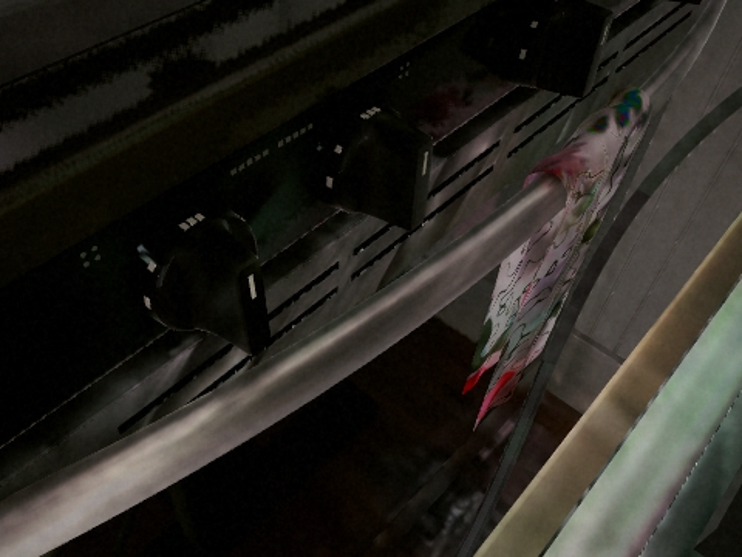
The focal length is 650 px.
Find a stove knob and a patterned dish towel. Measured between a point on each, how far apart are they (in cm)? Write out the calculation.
Stove knob: at (561, 33), depth ≈ 35.0 cm
Patterned dish towel: at (513, 300), depth ≈ 51.7 cm
Difference in the image plane ≈ 15.3 cm
Depth difference = 51.7 - 35.0 = 16.7 cm
Total distance = √(difference in the image plane² + depth difference²) = √(15.3² + 16.7²) = 22.6 cm
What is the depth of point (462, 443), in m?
0.916
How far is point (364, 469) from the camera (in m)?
0.605
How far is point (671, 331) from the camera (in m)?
0.208
